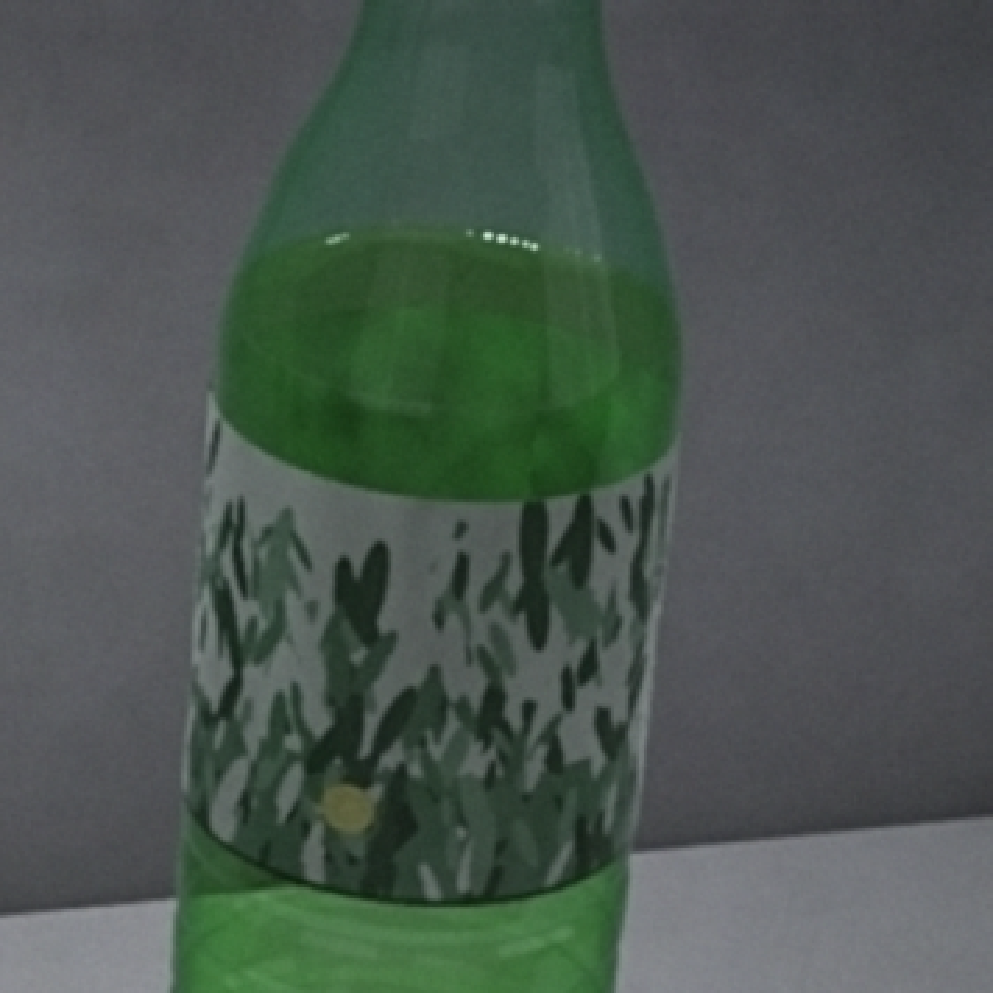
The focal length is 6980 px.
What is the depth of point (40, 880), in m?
1.114
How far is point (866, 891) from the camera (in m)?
1.136
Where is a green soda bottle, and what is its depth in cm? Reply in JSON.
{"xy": [475, 824], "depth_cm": 91.3}
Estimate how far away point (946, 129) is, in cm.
109.9
